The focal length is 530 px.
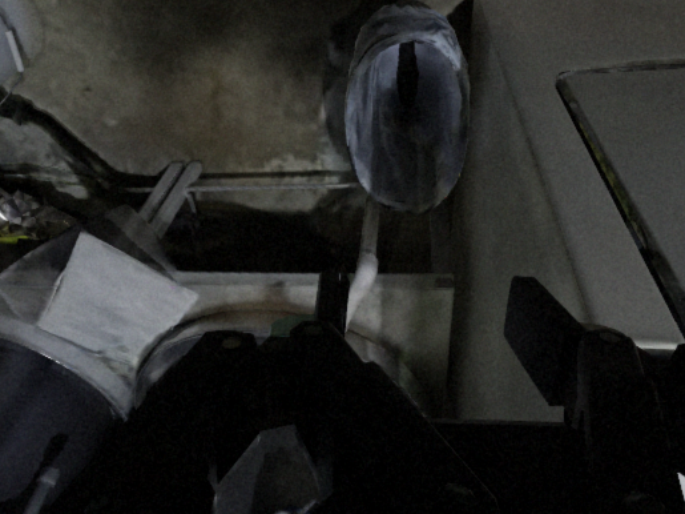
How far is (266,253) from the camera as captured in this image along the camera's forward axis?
1.383 m

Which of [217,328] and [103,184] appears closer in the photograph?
[217,328]

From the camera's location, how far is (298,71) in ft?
3.463

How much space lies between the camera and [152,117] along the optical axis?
115.9cm

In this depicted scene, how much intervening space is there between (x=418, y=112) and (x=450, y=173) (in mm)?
226

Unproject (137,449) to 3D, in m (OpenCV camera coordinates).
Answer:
(-0.033, 0.031, 0.085)

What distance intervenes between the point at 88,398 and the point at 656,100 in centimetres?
108.0

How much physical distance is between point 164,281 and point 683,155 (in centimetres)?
74.0

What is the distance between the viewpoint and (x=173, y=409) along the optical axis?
0.094 meters

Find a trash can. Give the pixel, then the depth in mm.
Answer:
(406, 83), 1038 mm

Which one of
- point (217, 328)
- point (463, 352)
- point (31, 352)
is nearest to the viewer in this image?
point (217, 328)

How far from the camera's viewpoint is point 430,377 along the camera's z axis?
0.969m

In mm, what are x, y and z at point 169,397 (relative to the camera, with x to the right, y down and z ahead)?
(-32, 26, 98)

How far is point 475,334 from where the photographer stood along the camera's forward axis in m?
0.799

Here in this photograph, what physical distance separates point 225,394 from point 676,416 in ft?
0.323

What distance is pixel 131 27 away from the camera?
103.3 centimetres

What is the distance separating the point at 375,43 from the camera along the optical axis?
0.753 meters

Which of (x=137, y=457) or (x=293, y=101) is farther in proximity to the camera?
(x=293, y=101)
